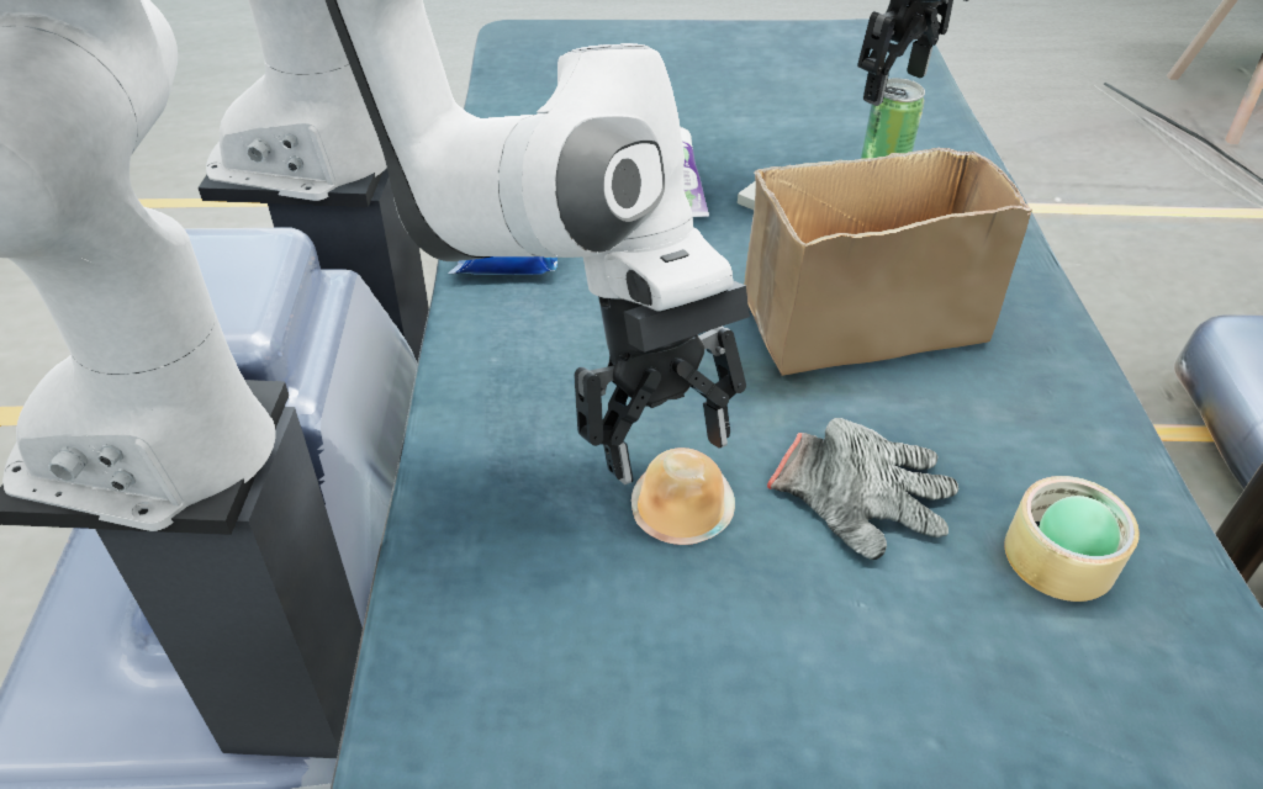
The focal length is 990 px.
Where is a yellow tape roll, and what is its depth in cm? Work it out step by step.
Pixel: (1047, 567)
Edge pixels: (1044, 592), (1098, 484)
Apparent size = √((1098 − 1044)² + (592 − 484)²) = 121 px
True size ≈ 10.3 cm
Distance = focal length × true size / apparent size = 990 × 10.3 / 121 = 84.3 cm
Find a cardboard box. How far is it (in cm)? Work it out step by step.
Pixel: (884, 236)
Edge pixels: (745, 274), (1022, 243)
Apparent size = √((1022 − 745)² + (274 − 243)²) = 279 px
True size ≈ 26.9 cm
Distance = focal length × true size / apparent size = 990 × 26.9 / 279 = 95.5 cm
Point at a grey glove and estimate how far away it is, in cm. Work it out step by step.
Pixel: (835, 465)
Edge pixels: (794, 440), (947, 533)
Apparent size = √((947 − 794)² + (533 − 440)²) = 179 px
True size ≈ 15.6 cm
Distance = focal length × true size / apparent size = 990 × 15.6 / 179 = 86.3 cm
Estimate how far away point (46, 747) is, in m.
1.156
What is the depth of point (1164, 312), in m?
2.272
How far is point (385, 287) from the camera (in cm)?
130.3
